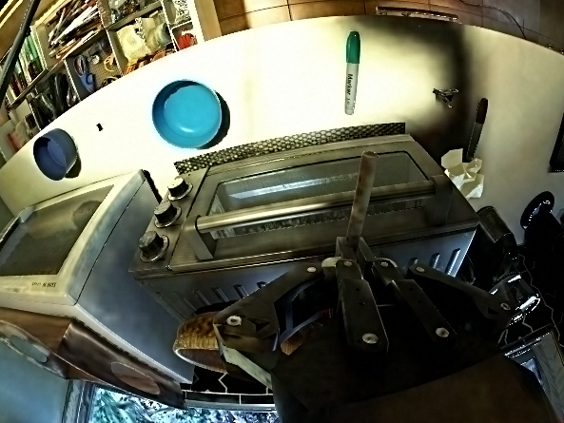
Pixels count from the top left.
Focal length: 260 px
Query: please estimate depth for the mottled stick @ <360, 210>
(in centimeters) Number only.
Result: 12.6
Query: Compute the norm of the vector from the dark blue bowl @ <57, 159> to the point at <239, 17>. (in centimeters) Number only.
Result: 101.2
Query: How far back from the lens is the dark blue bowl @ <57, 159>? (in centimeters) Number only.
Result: 42.1
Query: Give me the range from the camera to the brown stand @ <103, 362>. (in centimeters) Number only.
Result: 27.2
